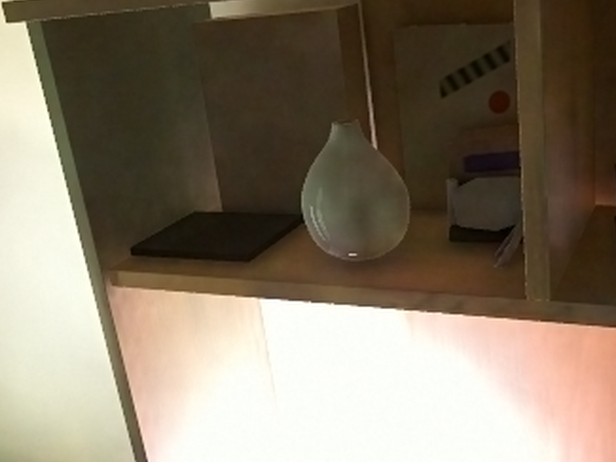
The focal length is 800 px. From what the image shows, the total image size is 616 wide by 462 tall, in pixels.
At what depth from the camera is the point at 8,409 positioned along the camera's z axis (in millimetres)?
1359

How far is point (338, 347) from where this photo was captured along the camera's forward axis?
1.002m

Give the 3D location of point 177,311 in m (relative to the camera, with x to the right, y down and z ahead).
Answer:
(-0.136, 0.084, 0.842)

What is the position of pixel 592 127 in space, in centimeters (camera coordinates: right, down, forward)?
(25.3, -9.2, 70.6)

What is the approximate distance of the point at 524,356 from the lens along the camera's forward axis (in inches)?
32.80

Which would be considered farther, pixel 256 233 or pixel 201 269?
pixel 256 233

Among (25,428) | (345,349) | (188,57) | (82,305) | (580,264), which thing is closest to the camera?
(580,264)

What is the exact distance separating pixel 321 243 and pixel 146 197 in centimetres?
21.0

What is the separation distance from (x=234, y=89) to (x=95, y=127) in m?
0.148

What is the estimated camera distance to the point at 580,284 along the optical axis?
0.580 m

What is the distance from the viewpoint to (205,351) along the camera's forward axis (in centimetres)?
89.0

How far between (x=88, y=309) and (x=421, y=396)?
0.533 metres

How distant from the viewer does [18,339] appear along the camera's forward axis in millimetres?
1282

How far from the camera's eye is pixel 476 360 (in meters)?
0.860

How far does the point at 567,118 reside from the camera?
0.594m

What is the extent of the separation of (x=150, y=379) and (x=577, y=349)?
1.417ft

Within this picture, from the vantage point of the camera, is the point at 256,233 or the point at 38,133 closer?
the point at 256,233
